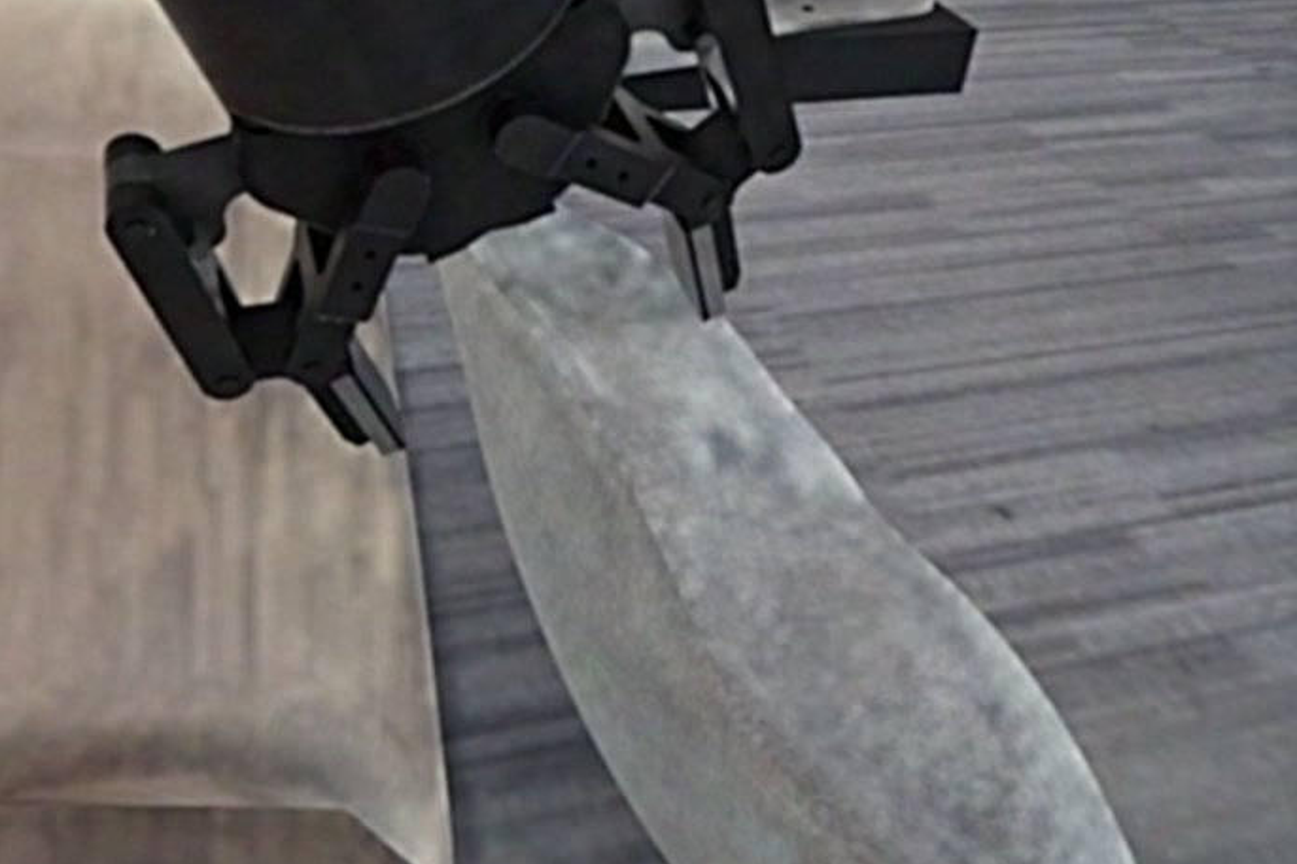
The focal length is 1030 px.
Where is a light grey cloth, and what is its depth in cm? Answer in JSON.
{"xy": [929, 838], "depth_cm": 18.3}
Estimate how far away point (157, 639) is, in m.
0.224
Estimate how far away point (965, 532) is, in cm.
76.4
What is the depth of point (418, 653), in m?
0.298
